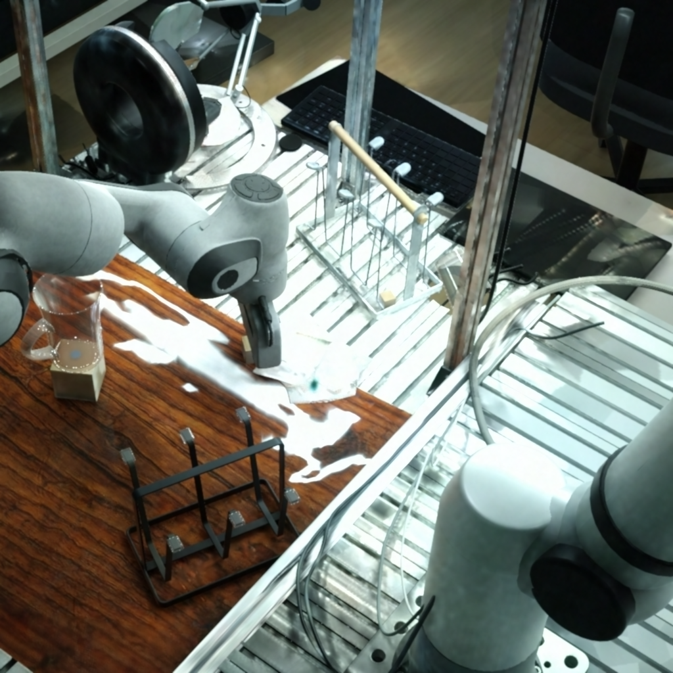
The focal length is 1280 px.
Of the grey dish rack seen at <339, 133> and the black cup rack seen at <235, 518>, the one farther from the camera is the grey dish rack.
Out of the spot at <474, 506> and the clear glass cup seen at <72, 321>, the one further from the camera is the clear glass cup seen at <72, 321>.
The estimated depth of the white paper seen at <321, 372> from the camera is 1.85 m.
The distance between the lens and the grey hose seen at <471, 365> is 1.76 m.
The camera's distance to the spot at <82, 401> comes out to 1.80 m.
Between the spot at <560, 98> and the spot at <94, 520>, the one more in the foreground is the spot at <94, 520>.
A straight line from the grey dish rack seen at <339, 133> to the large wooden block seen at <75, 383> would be 0.55 m long.
